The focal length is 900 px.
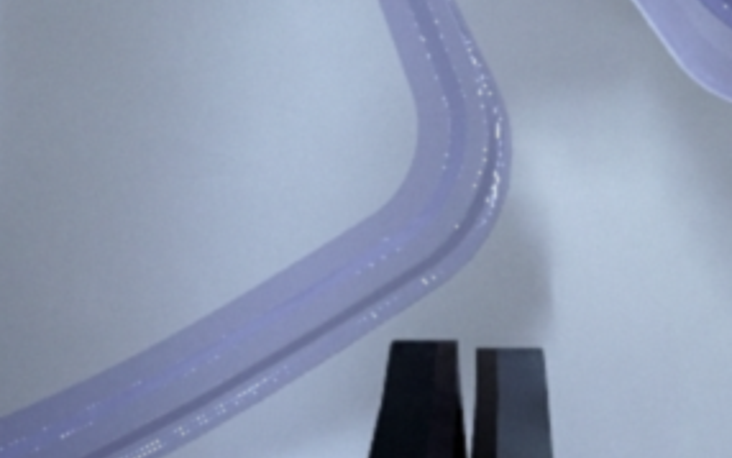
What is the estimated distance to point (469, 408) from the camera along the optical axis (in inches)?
6.80

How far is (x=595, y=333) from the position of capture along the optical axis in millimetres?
174

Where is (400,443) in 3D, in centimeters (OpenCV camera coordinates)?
(0.3, 1.8, 8.0)

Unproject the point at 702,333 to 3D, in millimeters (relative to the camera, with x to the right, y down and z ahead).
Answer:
(66, 21, 171)

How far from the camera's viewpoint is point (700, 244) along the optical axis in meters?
0.18

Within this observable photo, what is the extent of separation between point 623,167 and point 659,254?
0.065 feet

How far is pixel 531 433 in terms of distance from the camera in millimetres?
81

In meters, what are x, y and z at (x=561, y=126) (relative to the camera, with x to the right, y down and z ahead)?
(0.042, -0.022, 0.188)

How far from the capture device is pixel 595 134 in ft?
0.61

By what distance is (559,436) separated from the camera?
0.17 meters

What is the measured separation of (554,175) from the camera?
0.18 metres

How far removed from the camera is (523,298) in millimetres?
178

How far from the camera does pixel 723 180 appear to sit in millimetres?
180
